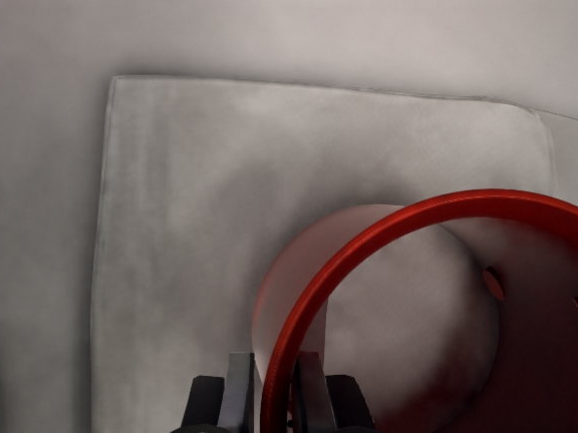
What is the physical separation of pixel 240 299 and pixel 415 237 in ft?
0.194

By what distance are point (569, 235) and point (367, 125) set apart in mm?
83

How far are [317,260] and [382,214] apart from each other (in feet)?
0.069

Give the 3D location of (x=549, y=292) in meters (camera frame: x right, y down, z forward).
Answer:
(0.068, 0.020, 0.165)

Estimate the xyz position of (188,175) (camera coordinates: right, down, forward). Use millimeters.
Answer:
(-31, -12, 187)

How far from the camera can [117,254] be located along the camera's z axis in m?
0.184

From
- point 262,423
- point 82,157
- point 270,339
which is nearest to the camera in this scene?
point 262,423

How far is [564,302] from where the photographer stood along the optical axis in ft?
0.527

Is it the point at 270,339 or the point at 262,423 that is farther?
the point at 270,339

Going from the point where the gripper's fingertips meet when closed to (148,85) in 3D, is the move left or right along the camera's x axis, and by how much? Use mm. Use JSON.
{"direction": "left", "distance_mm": 38}

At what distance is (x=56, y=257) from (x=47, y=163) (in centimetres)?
2.9

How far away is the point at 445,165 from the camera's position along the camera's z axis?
0.661ft

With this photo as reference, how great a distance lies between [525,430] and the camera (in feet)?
0.568

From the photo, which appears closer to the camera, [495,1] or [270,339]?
[270,339]

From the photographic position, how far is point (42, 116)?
0.616 feet

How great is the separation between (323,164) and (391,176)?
0.074 ft

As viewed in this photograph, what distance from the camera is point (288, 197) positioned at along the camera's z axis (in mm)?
195

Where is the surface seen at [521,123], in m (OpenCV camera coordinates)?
(0.075, -0.030, 0.204)

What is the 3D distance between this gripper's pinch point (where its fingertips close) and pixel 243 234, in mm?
63

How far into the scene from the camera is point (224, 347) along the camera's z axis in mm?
195

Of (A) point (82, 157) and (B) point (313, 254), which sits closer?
(B) point (313, 254)

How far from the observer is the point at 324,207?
19.7 cm

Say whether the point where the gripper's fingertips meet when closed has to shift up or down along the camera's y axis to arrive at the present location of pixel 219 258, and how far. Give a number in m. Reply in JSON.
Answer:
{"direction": "up", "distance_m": 0.025}

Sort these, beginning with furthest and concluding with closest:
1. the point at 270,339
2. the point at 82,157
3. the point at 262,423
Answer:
the point at 82,157
the point at 270,339
the point at 262,423

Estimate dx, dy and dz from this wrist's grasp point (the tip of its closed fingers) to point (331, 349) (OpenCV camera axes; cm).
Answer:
(1.7, 0.4, 5.9)

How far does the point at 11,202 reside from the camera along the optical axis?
7.41 inches

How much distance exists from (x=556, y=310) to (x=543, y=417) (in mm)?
30
